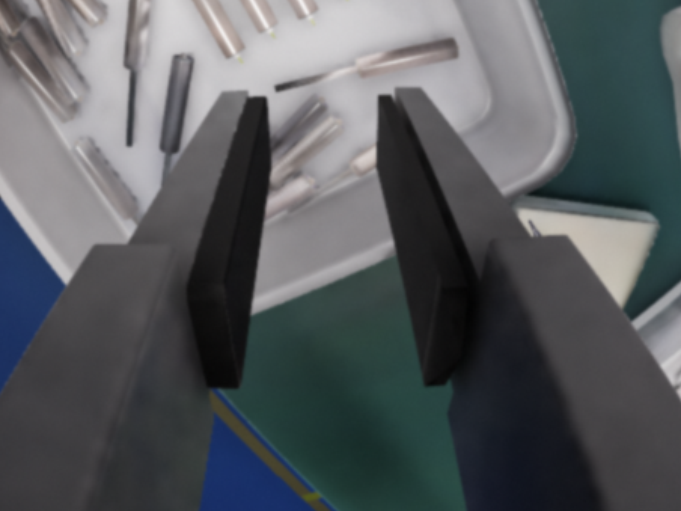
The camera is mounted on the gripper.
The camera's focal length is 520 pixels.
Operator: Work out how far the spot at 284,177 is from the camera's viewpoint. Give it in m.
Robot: Around 0.249 m.
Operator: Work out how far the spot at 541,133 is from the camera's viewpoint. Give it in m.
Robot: Around 0.220 m.
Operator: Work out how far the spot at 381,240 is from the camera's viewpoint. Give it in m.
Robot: Around 0.233 m.
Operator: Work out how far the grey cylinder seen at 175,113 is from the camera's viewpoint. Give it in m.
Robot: Around 0.227 m.
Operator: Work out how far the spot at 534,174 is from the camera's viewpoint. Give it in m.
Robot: Around 0.220 m.
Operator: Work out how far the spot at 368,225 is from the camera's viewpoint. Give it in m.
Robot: Around 0.242 m.
